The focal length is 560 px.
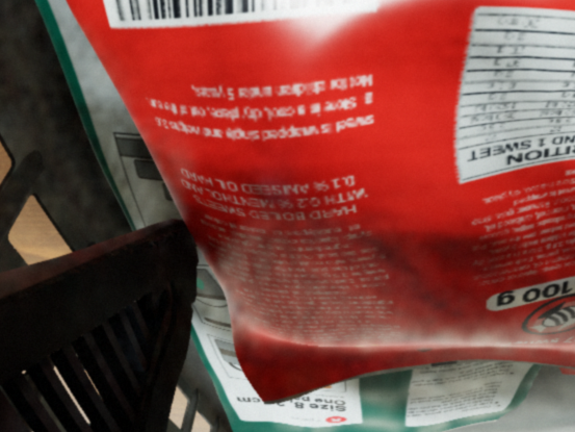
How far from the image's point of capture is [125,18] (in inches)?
3.02

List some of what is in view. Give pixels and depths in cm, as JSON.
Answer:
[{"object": "red bag", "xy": [435, 182], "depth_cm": 8.3}]

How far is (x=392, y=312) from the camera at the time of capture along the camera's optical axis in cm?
11.0

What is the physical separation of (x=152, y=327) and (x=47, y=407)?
60mm

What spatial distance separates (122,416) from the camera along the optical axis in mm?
90

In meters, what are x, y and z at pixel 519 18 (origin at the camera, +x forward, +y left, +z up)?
(0.061, -0.028, 0.025)

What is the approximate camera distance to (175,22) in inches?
2.88

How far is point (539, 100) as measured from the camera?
7.1 centimetres

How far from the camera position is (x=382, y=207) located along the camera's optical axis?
3.34 inches

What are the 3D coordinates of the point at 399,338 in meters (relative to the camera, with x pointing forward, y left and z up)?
(0.125, -0.025, -0.029)

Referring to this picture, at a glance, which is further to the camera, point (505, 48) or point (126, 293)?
point (126, 293)

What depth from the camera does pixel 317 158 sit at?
0.255 ft

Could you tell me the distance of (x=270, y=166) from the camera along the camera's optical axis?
7.9cm

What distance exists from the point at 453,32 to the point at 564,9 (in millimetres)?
14

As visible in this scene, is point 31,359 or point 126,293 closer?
point 31,359

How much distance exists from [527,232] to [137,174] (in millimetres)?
88

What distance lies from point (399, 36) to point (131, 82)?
0.042 meters
